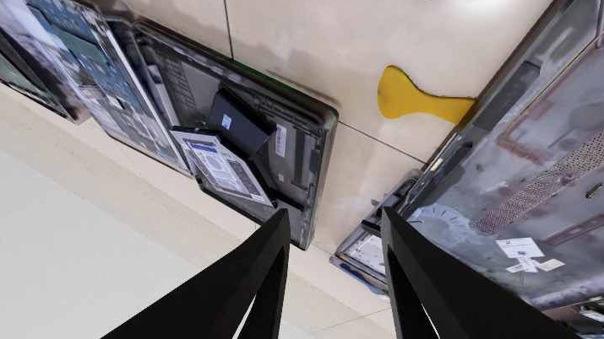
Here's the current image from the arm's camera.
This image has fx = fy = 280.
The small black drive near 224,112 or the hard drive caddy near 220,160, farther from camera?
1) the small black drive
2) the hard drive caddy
2) the hard drive caddy
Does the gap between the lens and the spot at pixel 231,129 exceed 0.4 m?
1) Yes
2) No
2) No
